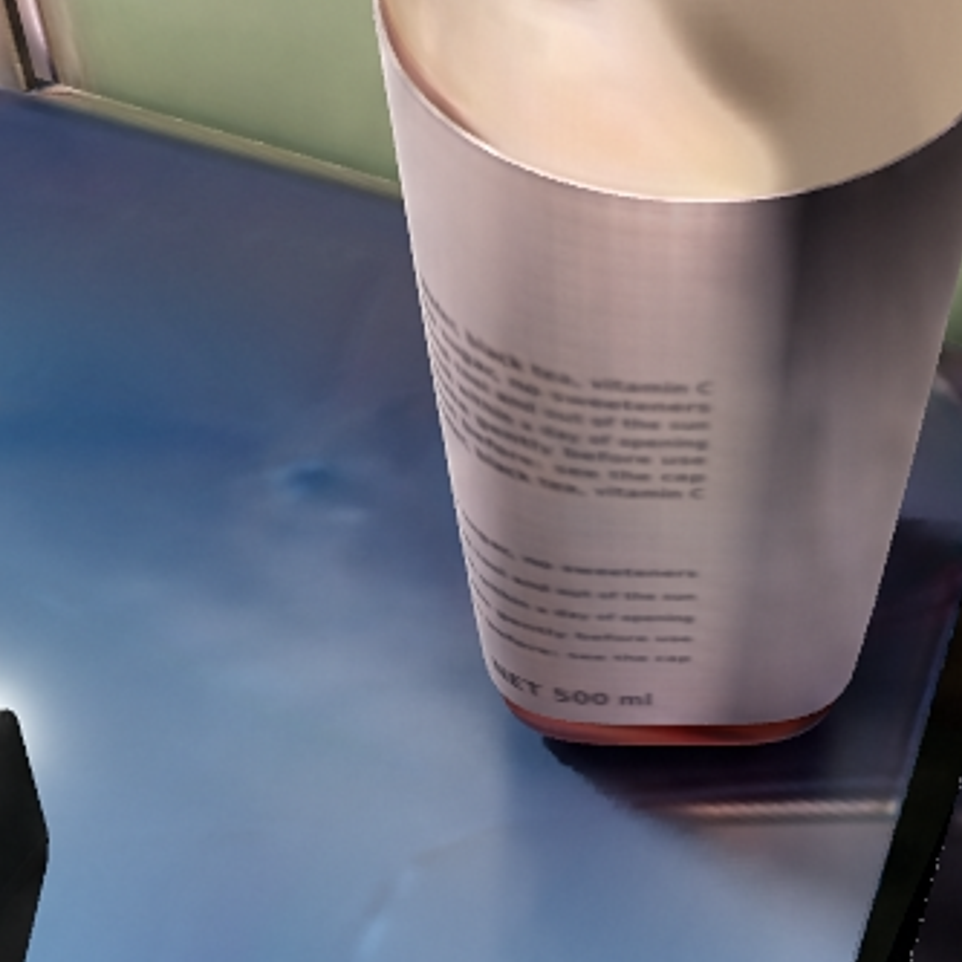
Q1. Tell me how far the end effector's fingertips are from the tea drink bottle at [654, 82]. A rough figure will do.
A1. 6 cm.

Q2. Determine whether the gripper is lined up with the point at [446, 405] to a tolerance of 1 cm. Write 1 for yes and 0 for no.
A2. 0

Q3. Do you need to move left to be aligned with the point at [700, 732]? Write 1 for yes and 0 for no.
A3. 0

Q4. fingertips to the point at [700, 732], forward component along the tool axis only? A rough figure will do.
A4. 10 cm.

Q5. In the direction the gripper is pointing, how far off is the point at [446, 405]? A rough figure will do.
A5. 8 cm.

